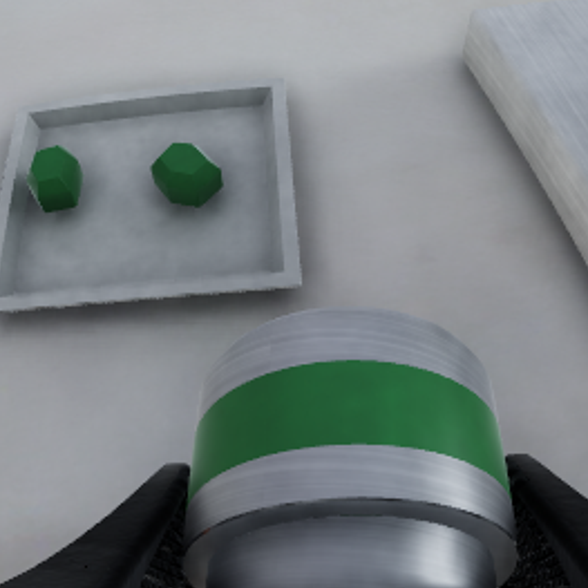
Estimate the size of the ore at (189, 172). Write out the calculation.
True span: about 1.6 cm
Edges: (166, 196), (207, 155)
Apparent span = sqrt((207 - 166)^2 + (196 - 155)^2) = 58 px
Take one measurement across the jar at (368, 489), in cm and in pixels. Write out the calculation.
True span: about 4.6 cm
Edges: (188, 489), (509, 489)
Apparent span = 509 - 188 = 321 px
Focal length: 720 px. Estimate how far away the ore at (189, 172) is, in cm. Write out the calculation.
Depth = focal length * true span / apparent span = 720 * 1.6 / 58 = 19.9 cm
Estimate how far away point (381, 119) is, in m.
0.211
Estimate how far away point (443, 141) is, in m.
0.208
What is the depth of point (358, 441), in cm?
9.2
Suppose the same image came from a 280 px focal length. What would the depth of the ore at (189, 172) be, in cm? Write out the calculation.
Depth = focal length * true span / apparent span = 280 * 1.6 / 58 = 7.7 cm
